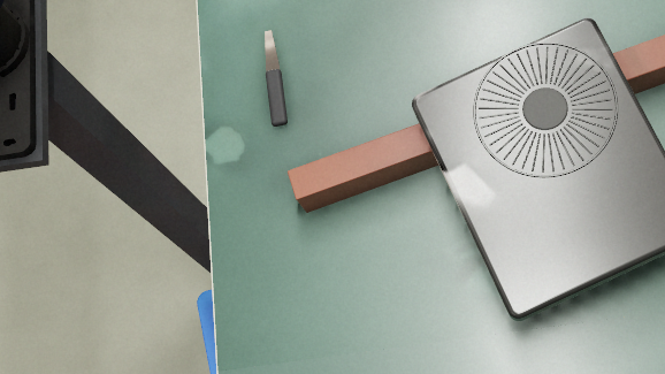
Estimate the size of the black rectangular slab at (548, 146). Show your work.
Actual span ~ 19.1 cm
Edges: (505, 54), (610, 279)
Span in the image = sqrt((610 - 505)**2 + (279 - 54)**2) = 248 px
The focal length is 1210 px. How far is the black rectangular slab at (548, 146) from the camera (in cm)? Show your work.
Depth = focal length * actual span / span in the image = 1210 * 19.1 / 248 = 93.2 cm
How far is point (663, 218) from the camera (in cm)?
86.5
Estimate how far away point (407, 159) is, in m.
0.915
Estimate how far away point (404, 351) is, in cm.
91.1
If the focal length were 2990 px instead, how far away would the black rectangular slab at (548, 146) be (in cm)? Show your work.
Depth = focal length * actual span / span in the image = 2990 * 19.1 / 248 = 230.3 cm
